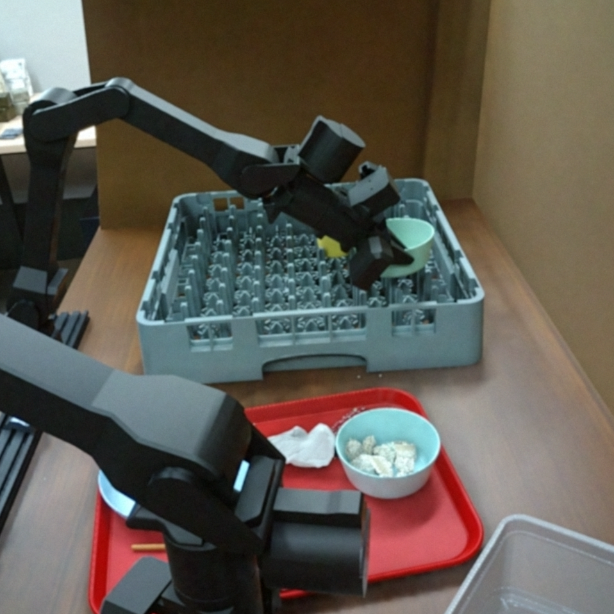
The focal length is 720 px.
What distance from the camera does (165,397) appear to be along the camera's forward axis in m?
0.419

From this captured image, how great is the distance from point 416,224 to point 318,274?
0.245 metres

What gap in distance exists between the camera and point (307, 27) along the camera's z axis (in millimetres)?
1383

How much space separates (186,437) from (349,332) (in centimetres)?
63.8

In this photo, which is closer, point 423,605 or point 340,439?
point 423,605

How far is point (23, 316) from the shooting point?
38.28 inches

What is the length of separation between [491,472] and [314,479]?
0.690 ft

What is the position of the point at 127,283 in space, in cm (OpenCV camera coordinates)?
(-33.1, -4.3, 132.8)

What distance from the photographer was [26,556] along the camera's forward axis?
0.785 m

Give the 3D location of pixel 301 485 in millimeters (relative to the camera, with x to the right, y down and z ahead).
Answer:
(-6, 210, 848)

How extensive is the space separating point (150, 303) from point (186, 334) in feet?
0.397

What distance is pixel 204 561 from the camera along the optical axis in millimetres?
433

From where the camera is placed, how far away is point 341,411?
0.962 meters

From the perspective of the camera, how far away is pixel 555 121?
108.7 centimetres

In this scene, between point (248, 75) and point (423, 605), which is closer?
point (423, 605)

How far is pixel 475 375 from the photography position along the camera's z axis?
102.1 cm

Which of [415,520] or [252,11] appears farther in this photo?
[252,11]
